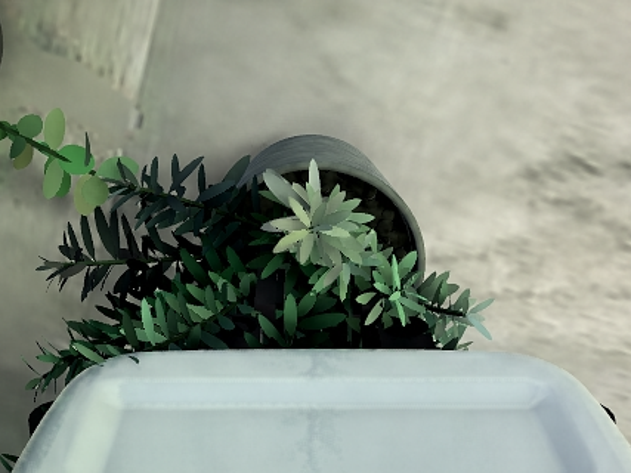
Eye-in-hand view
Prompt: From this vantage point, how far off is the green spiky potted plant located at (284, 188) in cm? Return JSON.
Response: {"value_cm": 17.5}

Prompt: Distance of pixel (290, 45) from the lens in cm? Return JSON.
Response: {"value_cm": 27.0}

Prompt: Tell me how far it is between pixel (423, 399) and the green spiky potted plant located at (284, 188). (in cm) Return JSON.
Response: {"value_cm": 6.2}

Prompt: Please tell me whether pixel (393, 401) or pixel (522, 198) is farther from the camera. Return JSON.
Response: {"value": "pixel (522, 198)"}

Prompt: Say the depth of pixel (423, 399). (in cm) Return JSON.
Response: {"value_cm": 13.5}

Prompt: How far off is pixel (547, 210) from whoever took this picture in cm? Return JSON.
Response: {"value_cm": 29.7}

